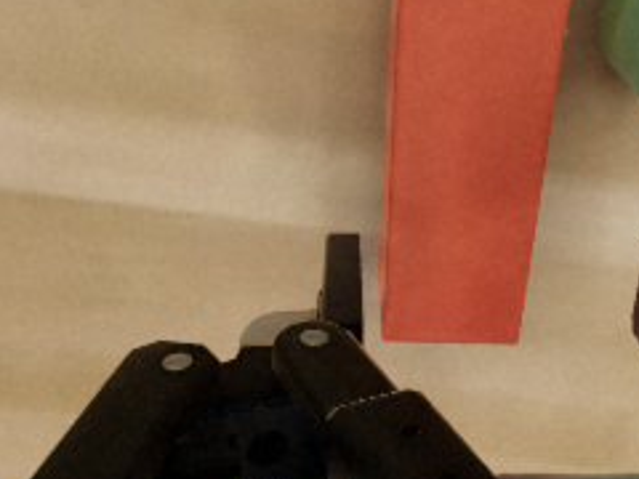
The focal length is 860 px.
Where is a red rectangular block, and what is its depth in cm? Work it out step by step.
Position in the image: (453, 192)
Opposite edges: (386, 106), (553, 114)
Apparent size = sqrt((553 - 386)^2 + (114 - 106)^2) = 167 px
Real size ≈ 3.7 cm
Distance = focal length * real size / apparent size = 860 * 3.7 / 167 = 19.1 cm
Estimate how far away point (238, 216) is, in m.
0.244
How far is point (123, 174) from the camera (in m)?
0.236
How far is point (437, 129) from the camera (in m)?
0.192
